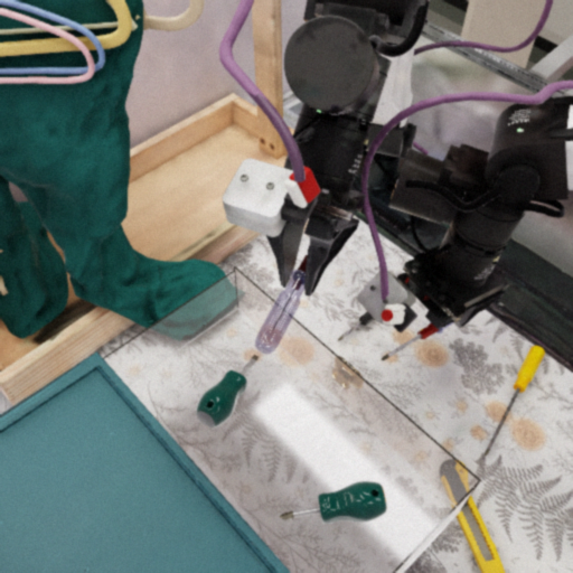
Q: which is nearer, the surface at x=355, y=365 or the pink clothes hanger located at x=87, y=76
A: the pink clothes hanger located at x=87, y=76
Q: Which of these two is further from the camera: the beige clothes hanger located at x=195, y=8, the surface at x=223, y=123?
A: the surface at x=223, y=123
Q: What depth does the camera see the short dark green screwdriver located at x=229, y=388 at? [cm]
A: about 64.8 cm
Q: Estimate the distance from the camera to the surface at x=241, y=244. [cm]
A: about 92.1 cm
Q: What depth would a depth sensor at the camera report for the surface at x=524, y=168? [cm]
A: about 51.4 cm
Q: Tell me how far it is between the beige clothes hanger located at x=195, y=8 and the surface at x=223, y=123. [cm]
A: about 51.9 cm
Q: What depth does the camera see the yellow-orange screwdriver located at x=531, y=366 at? [cm]
A: about 78.7 cm
Q: the surface at x=1, y=96 further from lens than the surface at x=416, y=3
Return a boolean.
A: true
